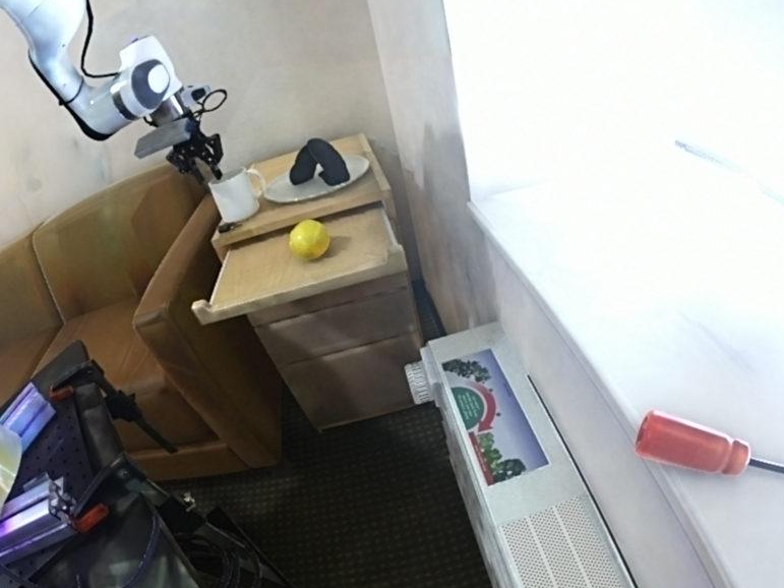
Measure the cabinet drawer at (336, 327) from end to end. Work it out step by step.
True size ≈ 38.2 cm
Edges: (264, 347), (412, 307)
Size in the image = √((412 - 264)² + (347 - 307)²) = 153 px
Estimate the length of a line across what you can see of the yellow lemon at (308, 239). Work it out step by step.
True size ≈ 6.9 cm
Edges: (295, 254), (323, 225)
Size in the image = √((323 - 295)² + (254 - 225)²) = 40 px
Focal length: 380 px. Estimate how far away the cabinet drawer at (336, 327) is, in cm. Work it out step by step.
Distance from the camera = focal length · true size / size in the image = 380 · 38.2 / 153 = 94.9 cm
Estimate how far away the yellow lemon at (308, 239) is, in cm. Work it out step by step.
Distance from the camera = focal length · true size / size in the image = 380 · 6.9 / 40 = 65.5 cm
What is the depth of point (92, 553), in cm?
21.7
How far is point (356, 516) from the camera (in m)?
0.913
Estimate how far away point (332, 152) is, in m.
0.773
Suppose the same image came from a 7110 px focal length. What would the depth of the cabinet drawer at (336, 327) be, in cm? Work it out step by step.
Distance from the camera = focal length · true size / size in the image = 7110 · 38.2 / 153 = 1775.2 cm
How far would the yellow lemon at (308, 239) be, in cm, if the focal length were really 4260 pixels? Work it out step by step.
Distance from the camera = focal length · true size / size in the image = 4260 · 6.9 / 40 = 734.9 cm
